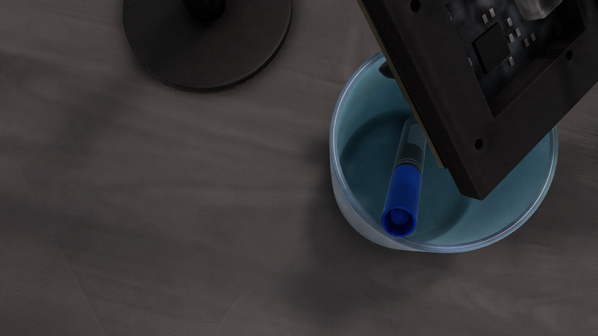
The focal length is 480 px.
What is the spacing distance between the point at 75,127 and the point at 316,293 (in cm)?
20.1

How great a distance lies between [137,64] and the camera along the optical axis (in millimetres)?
335

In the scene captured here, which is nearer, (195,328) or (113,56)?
(195,328)

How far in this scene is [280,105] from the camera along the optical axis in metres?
0.324

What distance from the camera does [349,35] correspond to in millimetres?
329

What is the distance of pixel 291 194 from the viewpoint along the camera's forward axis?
31.4 cm

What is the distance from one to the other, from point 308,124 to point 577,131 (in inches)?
6.81

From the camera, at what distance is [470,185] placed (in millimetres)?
88

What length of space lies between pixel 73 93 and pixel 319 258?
20.6 centimetres

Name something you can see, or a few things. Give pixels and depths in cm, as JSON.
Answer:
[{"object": "blue capped marker", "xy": [408, 152], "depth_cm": 23.8}]

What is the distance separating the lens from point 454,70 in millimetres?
81

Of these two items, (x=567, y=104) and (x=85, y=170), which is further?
(x=85, y=170)

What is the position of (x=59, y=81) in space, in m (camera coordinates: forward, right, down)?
(0.337, -0.170, -0.061)

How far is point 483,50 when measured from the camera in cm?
9.1

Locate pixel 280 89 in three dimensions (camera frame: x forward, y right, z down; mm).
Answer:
(326, -13, -53)

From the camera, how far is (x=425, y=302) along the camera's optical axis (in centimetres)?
29.8

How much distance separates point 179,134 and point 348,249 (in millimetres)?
137
